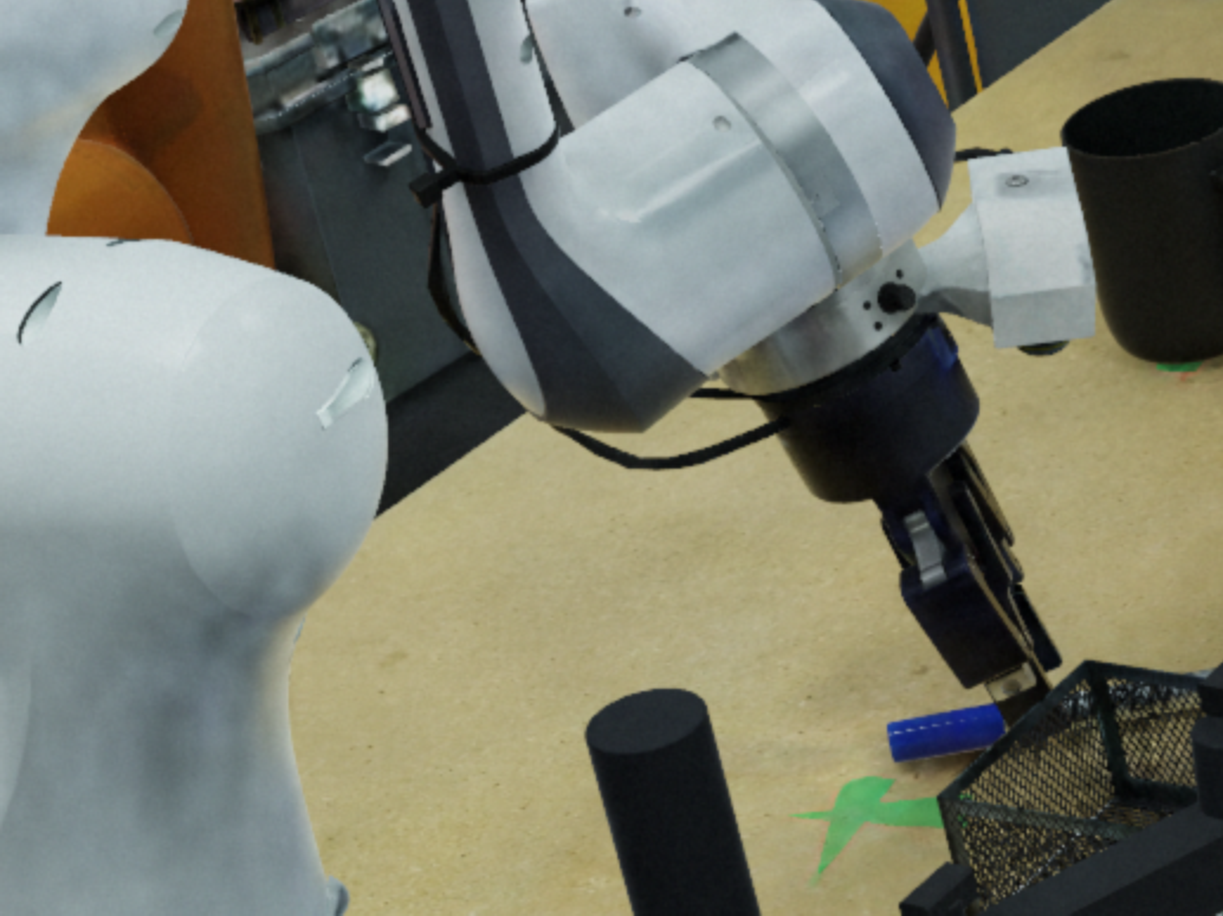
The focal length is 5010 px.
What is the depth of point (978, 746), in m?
1.936
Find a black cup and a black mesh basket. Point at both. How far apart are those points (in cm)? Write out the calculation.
Black cup: pixel (1209, 209), depth ~ 216.7 cm
Black mesh basket: pixel (1124, 784), depth ~ 188.1 cm
Difference across the image ~ 23.1 cm
Depth difference = 216.7 - 188.1 = 28.6 cm
Distance = sqrt(difference across the image**2 + depth difference**2) = sqrt(23.1**2 + 28.6**2) = 36.8 cm
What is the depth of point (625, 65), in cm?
177.8
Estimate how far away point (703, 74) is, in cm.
171.9
